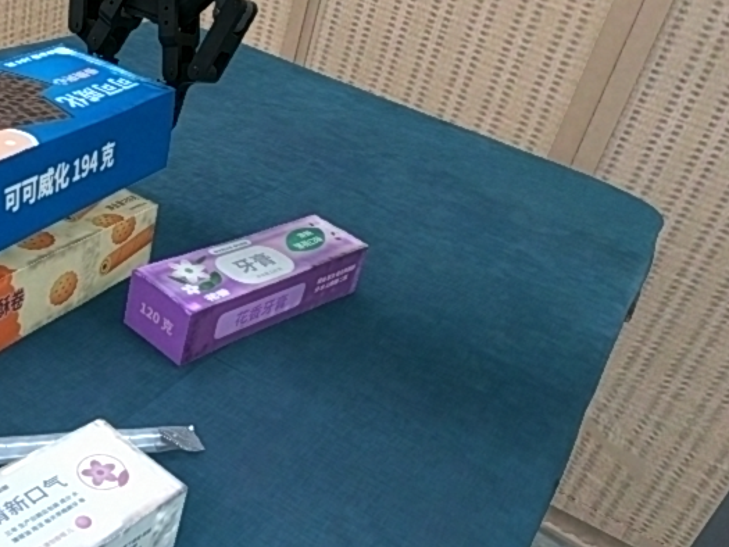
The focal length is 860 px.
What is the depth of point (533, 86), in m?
1.369
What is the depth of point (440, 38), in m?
1.443
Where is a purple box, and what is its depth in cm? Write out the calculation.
Location: (225, 276)
Endpoints: (231, 240), (261, 329)
Span in the image = sqrt((261 - 231)^2 + (329 - 240)^2) = 94 px
Real span ≈ 6.6 cm
Distance = focal length * real span / span in the image = 860 * 6.6 / 94 = 60.4 cm
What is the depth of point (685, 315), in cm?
136.5
